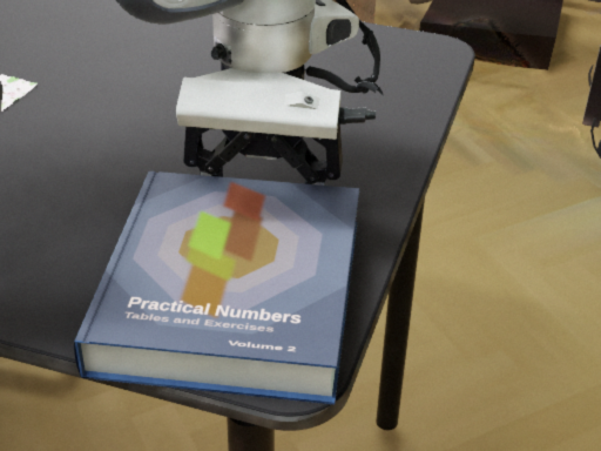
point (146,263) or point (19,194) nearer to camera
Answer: point (146,263)
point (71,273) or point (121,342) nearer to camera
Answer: point (121,342)
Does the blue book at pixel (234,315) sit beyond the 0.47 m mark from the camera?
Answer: yes
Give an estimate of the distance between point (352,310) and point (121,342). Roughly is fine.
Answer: around 0.21 m
